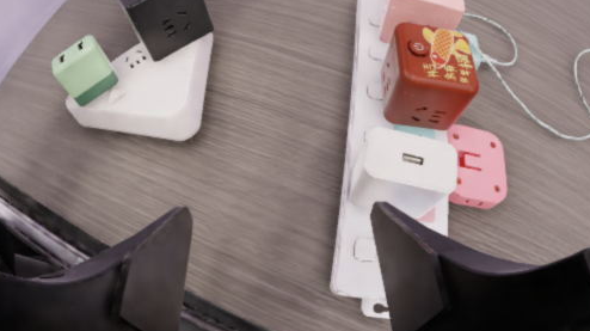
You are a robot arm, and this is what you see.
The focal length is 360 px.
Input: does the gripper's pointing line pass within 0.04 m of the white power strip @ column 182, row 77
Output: no
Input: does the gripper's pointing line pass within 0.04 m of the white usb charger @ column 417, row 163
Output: no
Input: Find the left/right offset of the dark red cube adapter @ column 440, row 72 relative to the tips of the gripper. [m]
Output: 0.105 m right
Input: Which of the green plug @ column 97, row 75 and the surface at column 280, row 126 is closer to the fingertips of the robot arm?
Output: the surface at column 280, row 126
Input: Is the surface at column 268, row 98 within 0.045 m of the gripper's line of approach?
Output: no
